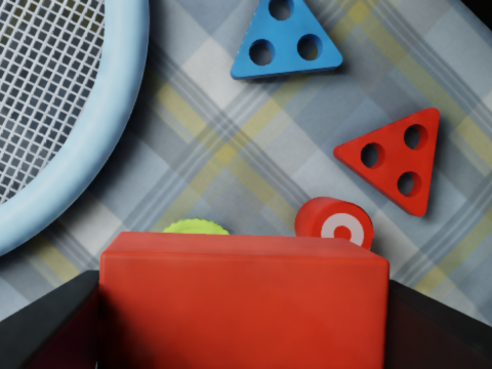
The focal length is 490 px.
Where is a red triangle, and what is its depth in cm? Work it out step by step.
Location: (393, 132)
Endpoints: (334, 149), (432, 163)
Size in pixels = √((432 − 334)² + (163 − 149)²) = 99 px
True size ≈ 4.6 cm
Depth = focal length × true size ÷ size in pixels = 490 × 4.6 ÷ 99 = 22.8 cm
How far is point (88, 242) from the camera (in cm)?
22.7
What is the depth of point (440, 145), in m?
0.23
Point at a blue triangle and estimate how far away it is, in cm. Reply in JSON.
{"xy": [283, 43], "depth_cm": 21.8}
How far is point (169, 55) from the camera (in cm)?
22.5
